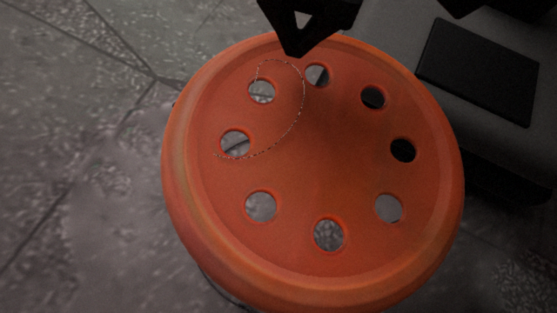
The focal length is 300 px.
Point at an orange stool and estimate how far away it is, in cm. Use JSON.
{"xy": [212, 196], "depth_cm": 24.4}
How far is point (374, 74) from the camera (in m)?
0.312
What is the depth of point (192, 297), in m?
0.508
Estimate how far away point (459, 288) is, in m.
0.563
